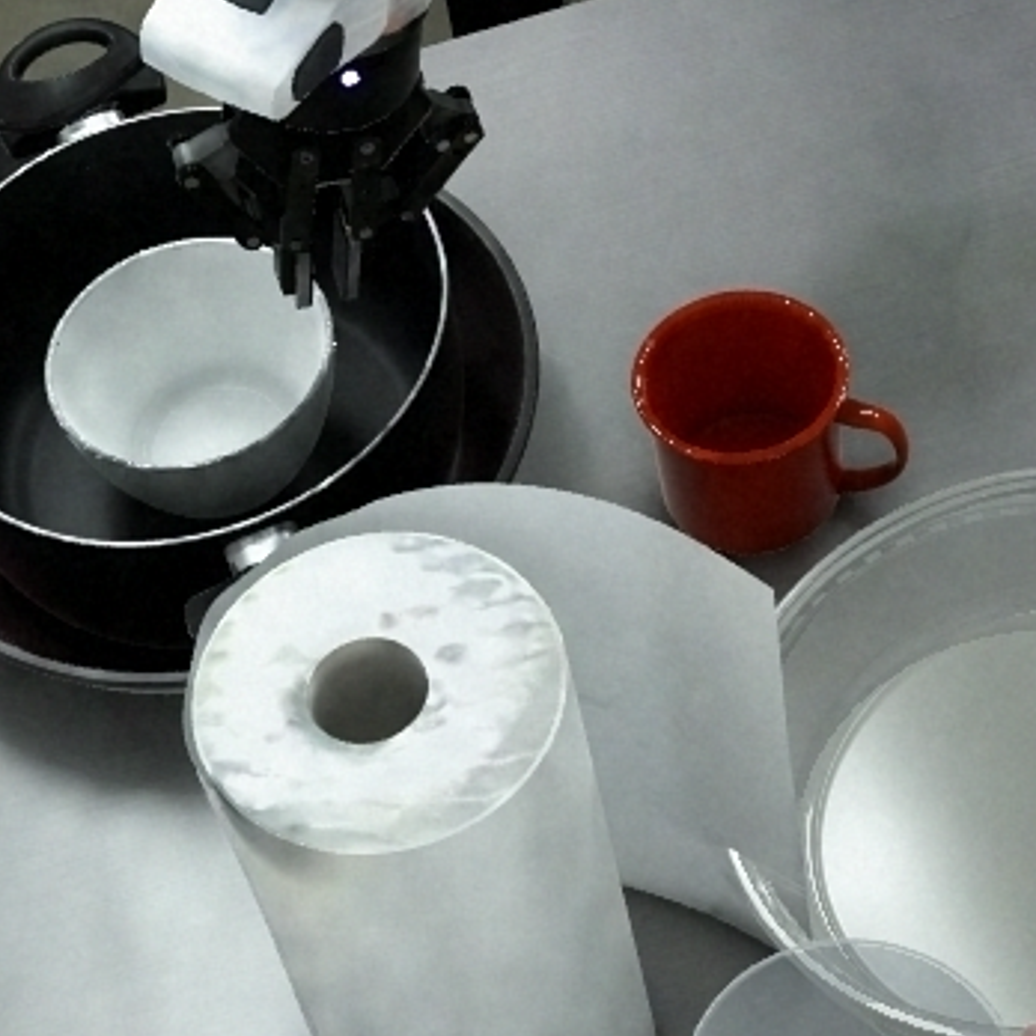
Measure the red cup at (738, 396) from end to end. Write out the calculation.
Real size ~ 11.3 cm
Edge pixels: (681, 307), (821, 524)
Size in the image = sqrt((821 - 681)**2 + (524 - 307)**2) = 258 px
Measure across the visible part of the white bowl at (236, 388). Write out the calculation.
Real size ~ 13.2 cm
Edge pixels: (45, 378), (332, 378)
Size in the image = 332 - 45 = 287 px
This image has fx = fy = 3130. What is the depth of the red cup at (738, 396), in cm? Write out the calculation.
Depth = focal length * real size / size in the image = 3130 * 11.3 / 258 = 137.1 cm
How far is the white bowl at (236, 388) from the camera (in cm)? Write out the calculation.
Depth = focal length * real size / size in the image = 3130 * 13.2 / 287 = 144.0 cm
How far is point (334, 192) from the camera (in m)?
1.45
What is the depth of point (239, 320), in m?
1.45
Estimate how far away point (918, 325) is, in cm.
142.0
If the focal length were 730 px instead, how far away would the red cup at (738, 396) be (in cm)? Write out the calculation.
Depth = focal length * real size / size in the image = 730 * 11.3 / 258 = 32.0 cm
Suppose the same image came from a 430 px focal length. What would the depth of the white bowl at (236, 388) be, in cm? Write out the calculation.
Depth = focal length * real size / size in the image = 430 * 13.2 / 287 = 19.8 cm
